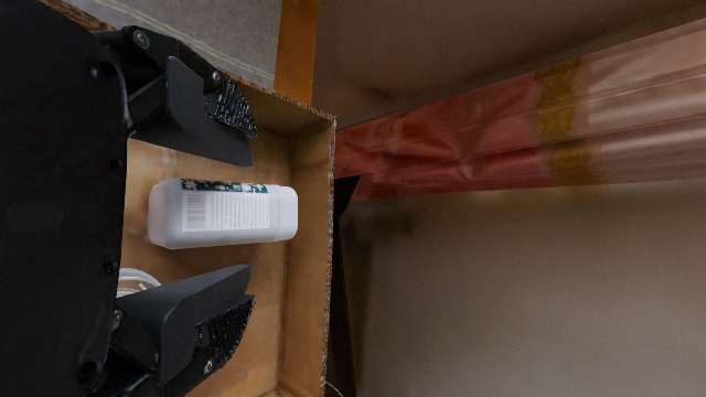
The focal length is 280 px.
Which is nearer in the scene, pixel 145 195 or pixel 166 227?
pixel 166 227

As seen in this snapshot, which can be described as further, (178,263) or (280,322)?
(280,322)

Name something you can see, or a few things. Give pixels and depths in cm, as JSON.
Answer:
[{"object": "white plastic bottle", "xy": [246, 211], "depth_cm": 18.1}]

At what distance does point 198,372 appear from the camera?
0.116m

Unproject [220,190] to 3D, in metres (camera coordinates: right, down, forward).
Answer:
(-0.081, -0.005, 0.172)

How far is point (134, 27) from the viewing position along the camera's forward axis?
8.9cm

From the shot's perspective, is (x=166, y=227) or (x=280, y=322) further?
(x=280, y=322)

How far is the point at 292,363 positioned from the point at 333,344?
33.49 inches

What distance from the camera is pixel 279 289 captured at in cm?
26.2

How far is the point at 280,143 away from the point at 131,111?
0.609 feet

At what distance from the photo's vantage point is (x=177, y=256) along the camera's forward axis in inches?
8.02

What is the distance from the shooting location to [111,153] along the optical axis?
6.6 centimetres

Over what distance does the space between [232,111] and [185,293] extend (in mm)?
88

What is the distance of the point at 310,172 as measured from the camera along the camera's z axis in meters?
0.254

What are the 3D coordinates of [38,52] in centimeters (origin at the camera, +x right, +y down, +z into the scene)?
(-5.8, -2.7, 5.2)

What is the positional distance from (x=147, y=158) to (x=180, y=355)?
0.477 ft

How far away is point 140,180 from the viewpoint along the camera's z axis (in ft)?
0.626

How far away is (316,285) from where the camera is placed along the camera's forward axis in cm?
23.6
